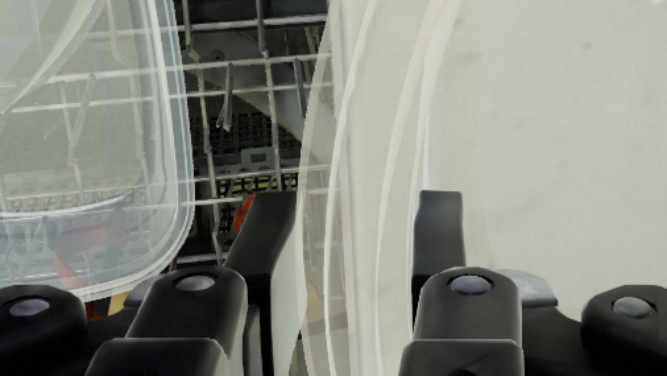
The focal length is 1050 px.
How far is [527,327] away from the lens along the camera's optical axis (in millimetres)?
127

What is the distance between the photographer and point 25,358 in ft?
0.39

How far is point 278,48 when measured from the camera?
1.04 meters

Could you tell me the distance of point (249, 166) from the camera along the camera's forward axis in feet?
2.81

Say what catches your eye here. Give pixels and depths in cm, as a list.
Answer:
- clear lunch box (20, 5): 50.8 cm
- dishwasher rack (252, 73): 67.7 cm

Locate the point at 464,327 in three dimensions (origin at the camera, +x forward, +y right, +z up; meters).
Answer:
(0.115, 0.014, -0.015)

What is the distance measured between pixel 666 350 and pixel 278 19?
20.14 inches

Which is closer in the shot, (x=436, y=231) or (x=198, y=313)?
(x=198, y=313)

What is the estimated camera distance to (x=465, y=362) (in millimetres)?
99

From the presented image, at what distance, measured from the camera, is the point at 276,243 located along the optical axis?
148mm

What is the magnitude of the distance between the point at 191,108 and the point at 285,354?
92.7 centimetres

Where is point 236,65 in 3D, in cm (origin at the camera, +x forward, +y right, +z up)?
(64.4, -5.9, 7.5)

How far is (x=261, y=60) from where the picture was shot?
643 mm

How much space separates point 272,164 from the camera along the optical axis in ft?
2.82

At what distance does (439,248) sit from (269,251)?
23 mm

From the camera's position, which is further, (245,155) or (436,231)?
(245,155)

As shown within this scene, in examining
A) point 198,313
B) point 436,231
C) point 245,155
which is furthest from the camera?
point 245,155
